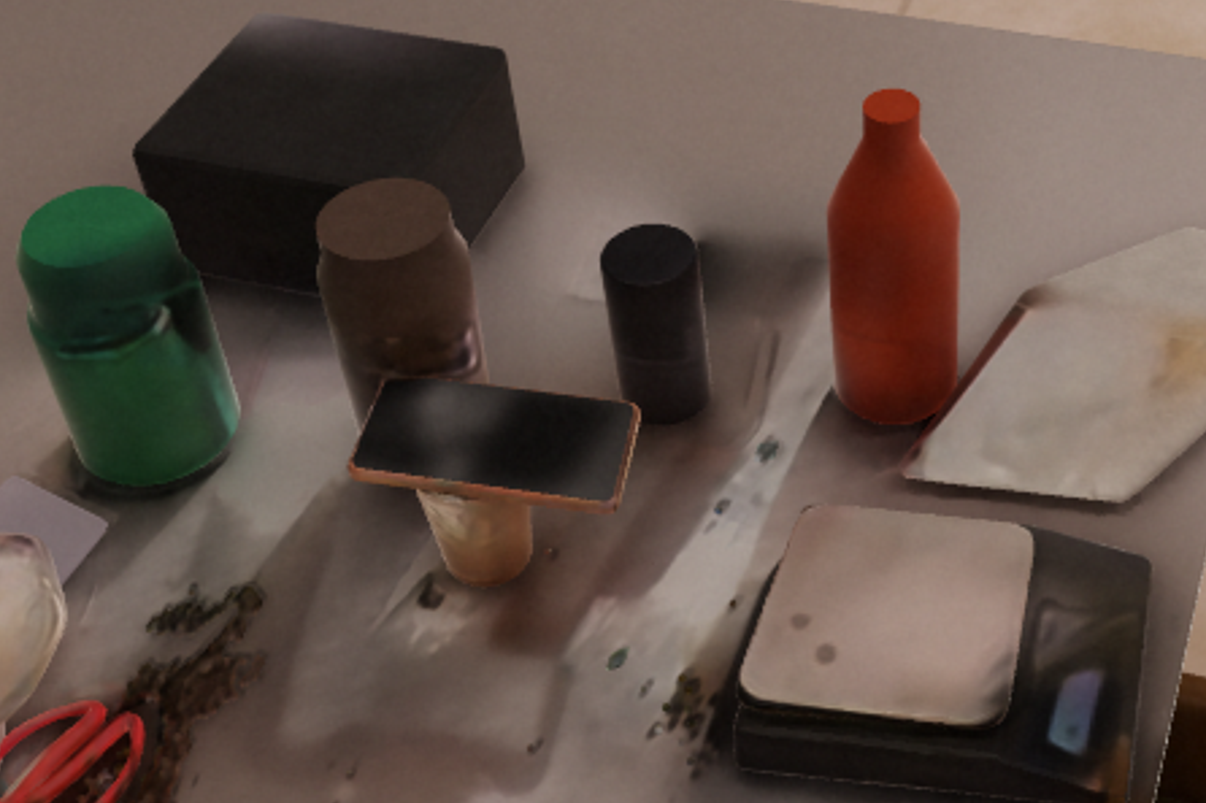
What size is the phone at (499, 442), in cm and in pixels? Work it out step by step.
Real span ≈ 16.2 cm
Edge pixels: (362, 426), (629, 459)
Apparent span = √((629 - 362)² + (459 - 426)²) = 269 px
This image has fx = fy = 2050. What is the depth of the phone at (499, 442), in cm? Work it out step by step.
Distance = focal length · real span / apparent span = 2050 · 16.2 / 269 = 123.5 cm
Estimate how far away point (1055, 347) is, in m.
1.350
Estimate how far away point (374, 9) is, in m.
1.695
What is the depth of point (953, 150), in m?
1.548
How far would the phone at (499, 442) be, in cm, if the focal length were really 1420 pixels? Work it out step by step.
Distance = focal length · real span / apparent span = 1420 · 16.2 / 269 = 85.5 cm
